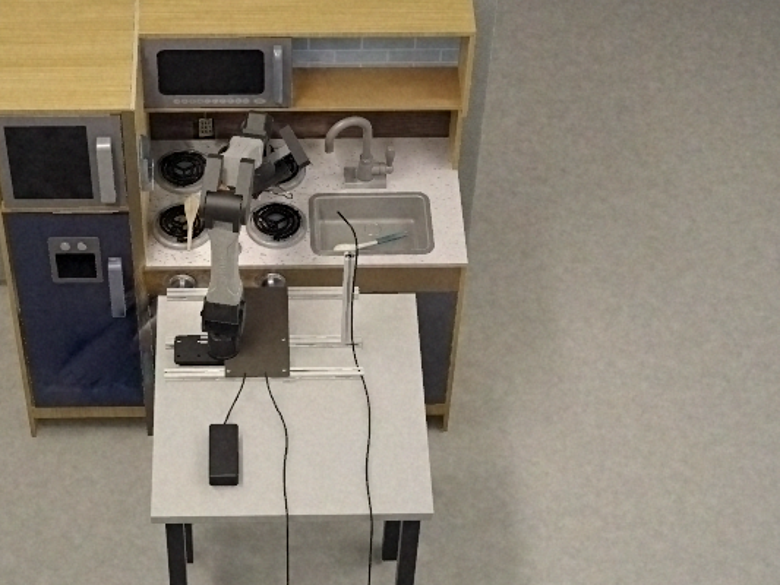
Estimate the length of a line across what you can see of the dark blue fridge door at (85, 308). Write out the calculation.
Actual size: about 25.7 cm
Endpoints: (20, 314), (137, 305)
Apparent size = sqrt((137 - 20)^2 + (314 - 305)^2) = 117 px
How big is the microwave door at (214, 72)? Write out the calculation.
Actual size: about 30.8 cm
Endpoints: (142, 73), (290, 71)
Apparent size = sqrt((290 - 142)^2 + (73 - 71)^2) = 148 px
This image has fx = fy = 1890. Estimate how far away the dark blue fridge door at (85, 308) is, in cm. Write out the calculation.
Distance = focal length * actual size / apparent size = 1890 * 25.7 / 117 = 415.2 cm
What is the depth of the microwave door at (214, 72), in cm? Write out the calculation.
Distance = focal length * actual size / apparent size = 1890 * 30.8 / 148 = 393.3 cm
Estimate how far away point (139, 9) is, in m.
3.859
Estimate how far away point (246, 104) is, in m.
3.971
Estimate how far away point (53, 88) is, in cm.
370.2
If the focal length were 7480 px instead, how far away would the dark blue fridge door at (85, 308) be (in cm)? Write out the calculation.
Distance = focal length * actual size / apparent size = 7480 * 25.7 / 117 = 1643.0 cm
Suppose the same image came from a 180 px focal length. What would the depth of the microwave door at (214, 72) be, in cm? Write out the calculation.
Distance = focal length * actual size / apparent size = 180 * 30.8 / 148 = 37.5 cm
